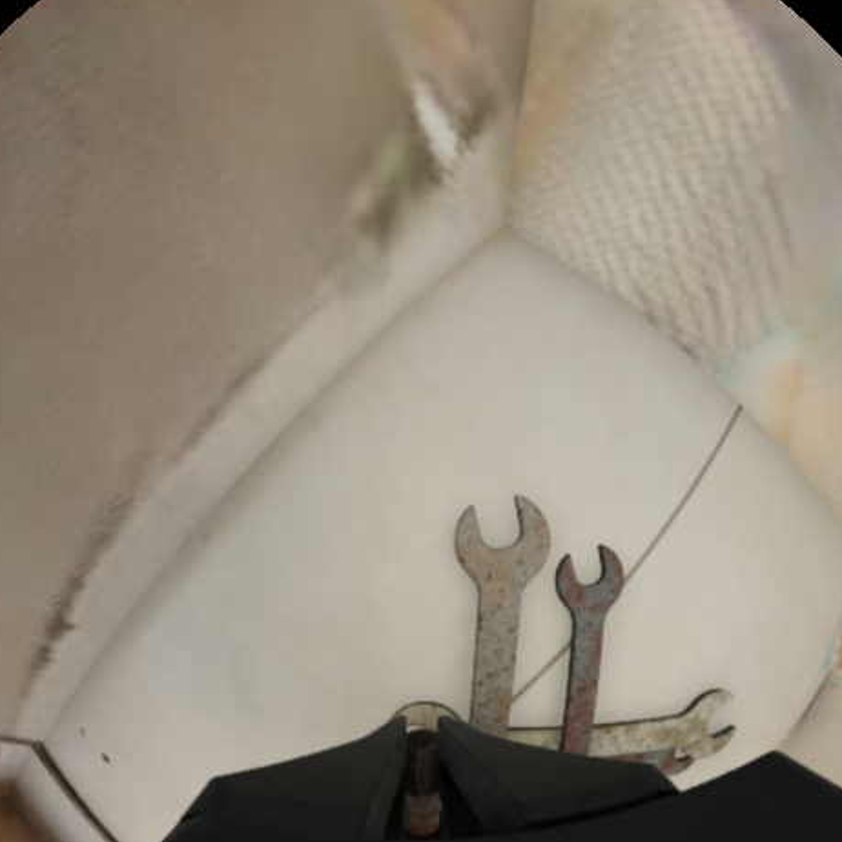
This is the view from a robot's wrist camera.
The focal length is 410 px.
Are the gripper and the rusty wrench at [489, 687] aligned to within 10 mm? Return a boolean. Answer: false
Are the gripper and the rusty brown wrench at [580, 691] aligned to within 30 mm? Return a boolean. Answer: false
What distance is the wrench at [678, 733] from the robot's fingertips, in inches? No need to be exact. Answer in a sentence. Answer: The wrench at [678, 733] lies roughly 4 in from the fingertips.
